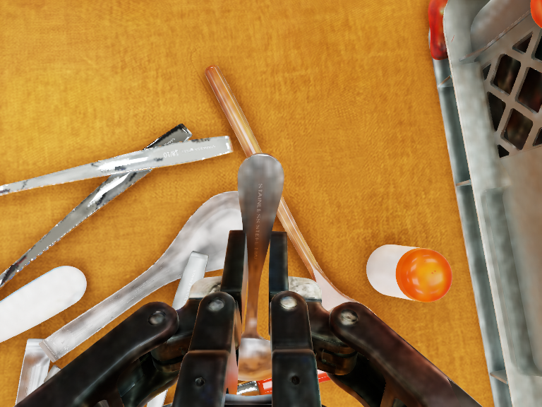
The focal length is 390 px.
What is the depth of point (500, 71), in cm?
25.6
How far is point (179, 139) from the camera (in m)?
0.256
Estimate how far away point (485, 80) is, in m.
0.250
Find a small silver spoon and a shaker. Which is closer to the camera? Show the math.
Small silver spoon: pixel (260, 170), depth ≈ 14.7 cm
Shaker: pixel (392, 265), depth ≈ 22.0 cm
Depths: 14.7 < 22.0
Answer: small silver spoon
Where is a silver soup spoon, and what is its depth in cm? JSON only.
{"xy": [202, 234], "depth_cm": 25.1}
